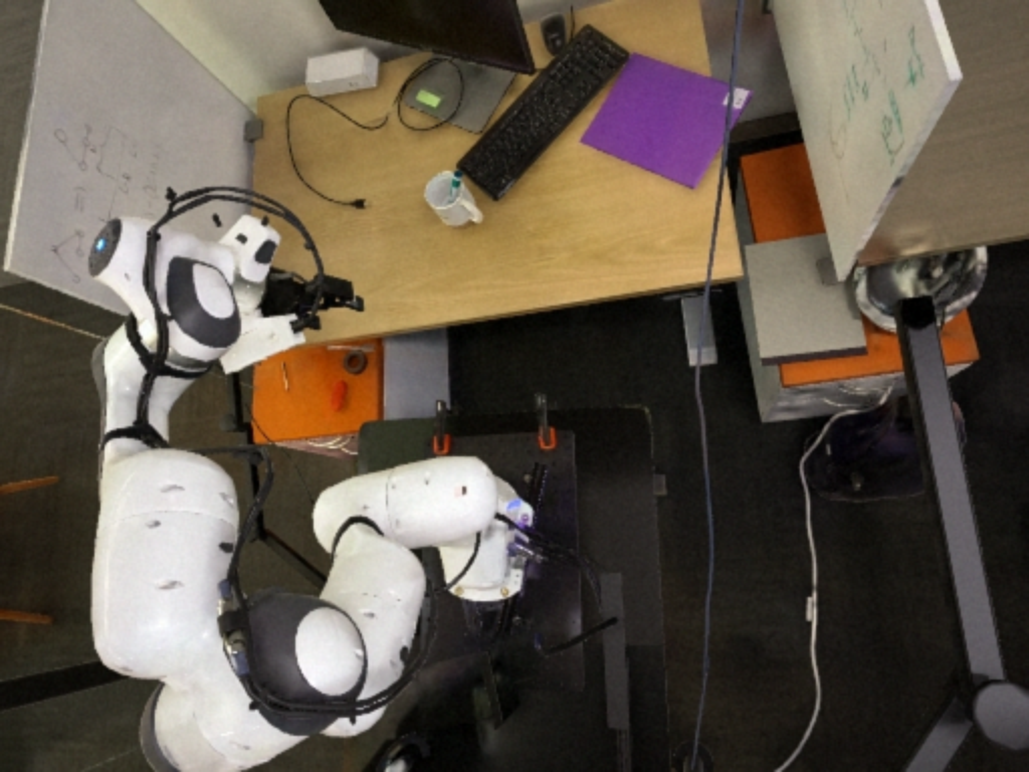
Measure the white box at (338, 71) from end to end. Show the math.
Physical span: about 18.8 cm
Endpoints: (305, 77), (377, 65)
Span in pixels = sqrt((377 - 305)^2 + (77 - 65)^2) = 73 px
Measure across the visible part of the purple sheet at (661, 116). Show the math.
Physical span: about 24.2 cm
Endpoints: (641, 166), (682, 68)
Span in pixels = sqrt((682 - 641)^2 + (166 - 68)^2) = 106 px
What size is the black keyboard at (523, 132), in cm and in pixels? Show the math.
Physical span: about 45.4 cm
Endpoints: (475, 184), (610, 38)
Span in pixels = sqrt((610 - 475)^2 + (184 - 38)^2) = 199 px
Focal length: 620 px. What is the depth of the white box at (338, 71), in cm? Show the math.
Depth = focal length * physical span / span in pixels = 620 * 18.8 / 73 = 159.7 cm
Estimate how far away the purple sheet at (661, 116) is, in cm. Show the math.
Depth = focal length * physical span / span in pixels = 620 * 24.2 / 106 = 141.5 cm
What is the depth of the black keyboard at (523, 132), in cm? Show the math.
Depth = focal length * physical span / span in pixels = 620 * 45.4 / 199 = 141.4 cm
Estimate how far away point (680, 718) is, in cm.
179.5
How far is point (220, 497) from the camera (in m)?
0.55
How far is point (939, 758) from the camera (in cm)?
39.8
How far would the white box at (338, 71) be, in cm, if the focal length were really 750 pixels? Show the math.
Depth = focal length * physical span / span in pixels = 750 * 18.8 / 73 = 193.2 cm
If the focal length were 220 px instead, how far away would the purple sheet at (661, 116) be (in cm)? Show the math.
Depth = focal length * physical span / span in pixels = 220 * 24.2 / 106 = 50.2 cm
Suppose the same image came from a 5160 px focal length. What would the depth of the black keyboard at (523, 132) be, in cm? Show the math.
Depth = focal length * physical span / span in pixels = 5160 * 45.4 / 199 = 1177.2 cm
